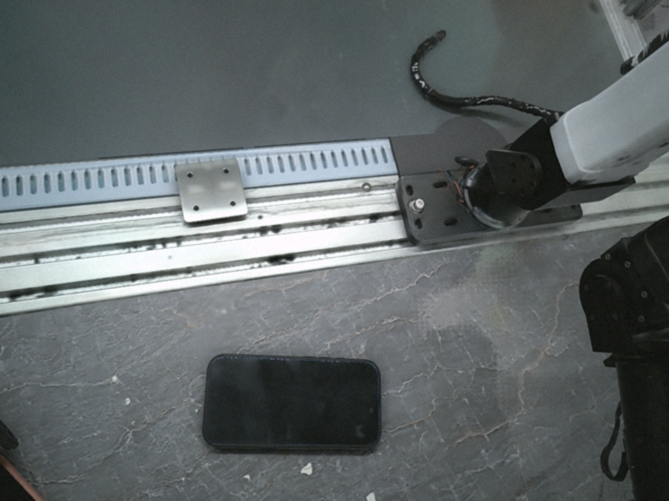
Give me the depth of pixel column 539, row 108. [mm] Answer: 591mm.
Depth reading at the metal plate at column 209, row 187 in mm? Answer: 506mm.
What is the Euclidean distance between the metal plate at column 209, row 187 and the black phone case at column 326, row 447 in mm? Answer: 252mm.
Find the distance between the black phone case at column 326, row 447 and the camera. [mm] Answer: 457mm.
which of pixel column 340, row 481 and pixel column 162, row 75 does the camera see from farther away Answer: Pixel column 162, row 75.
